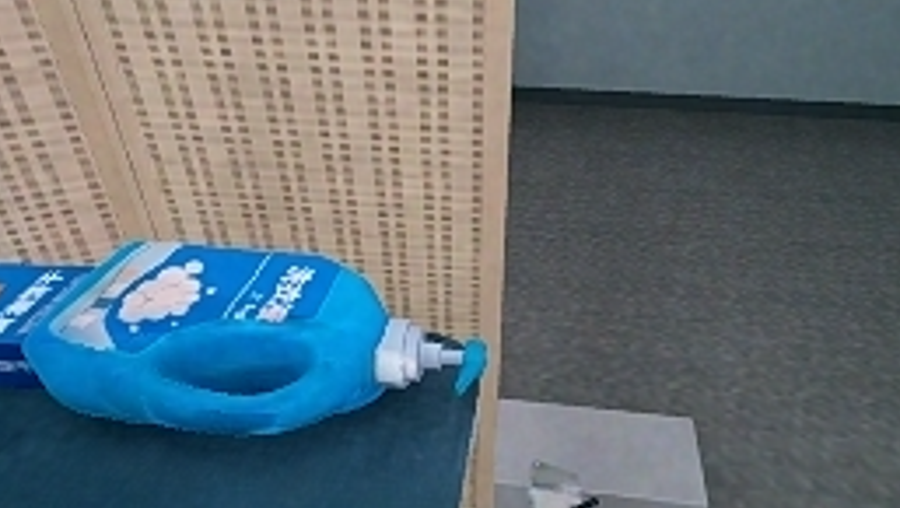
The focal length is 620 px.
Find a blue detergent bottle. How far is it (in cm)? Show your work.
Location: (278, 373)
Endpoints: (35, 325), (374, 352)
Size in the image = sqrt((374 - 35)^2 + (352 - 325)^2) = 340 px
Physical size: about 20.5 cm
Distance = focal length * physical size / size in the image = 620 * 20.5 / 340 = 37.4 cm
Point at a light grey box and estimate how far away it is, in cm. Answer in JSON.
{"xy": [607, 467], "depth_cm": 121.4}
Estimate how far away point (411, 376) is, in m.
0.41
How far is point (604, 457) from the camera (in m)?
1.24
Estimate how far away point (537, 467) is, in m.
1.21
